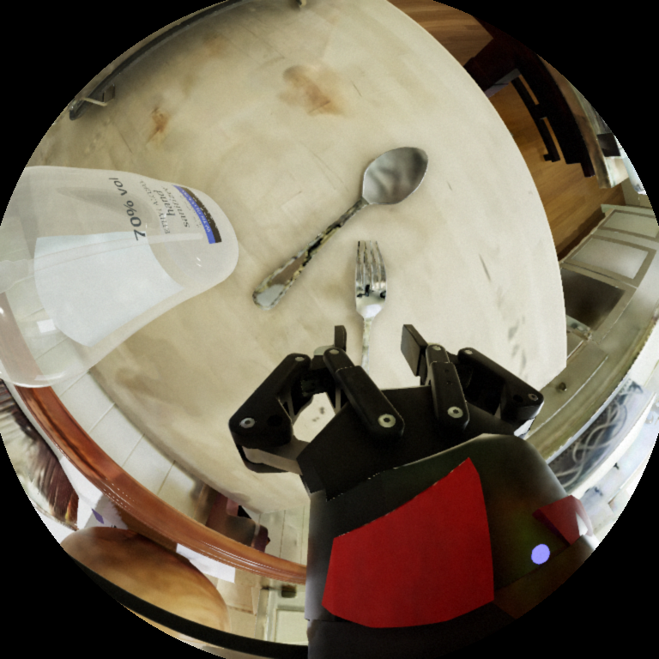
in-plane offset from the gripper axis to the silver fork = left: 0.0 centimetres, up: 1.9 centimetres
shift to point the gripper at pixel (392, 159) = right: 1.9 centimetres, up: 13.7 centimetres
EE-frame delta to the silver spoon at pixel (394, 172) = right: 2.1 centimetres, up: 12.6 centimetres, forward: 4.3 centimetres
